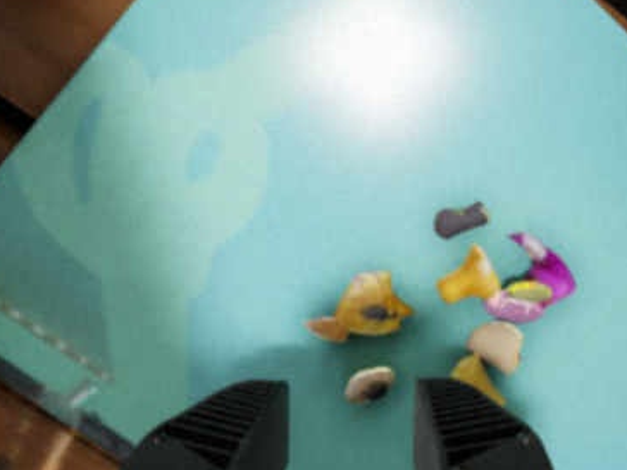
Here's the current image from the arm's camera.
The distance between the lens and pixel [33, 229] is 9 in.
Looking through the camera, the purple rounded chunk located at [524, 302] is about 8 in away.
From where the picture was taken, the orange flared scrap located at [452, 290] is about 8 in away.
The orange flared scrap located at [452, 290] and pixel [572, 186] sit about 2 in from each other.
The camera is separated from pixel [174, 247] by 9 in.
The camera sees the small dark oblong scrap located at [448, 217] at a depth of 8 in.
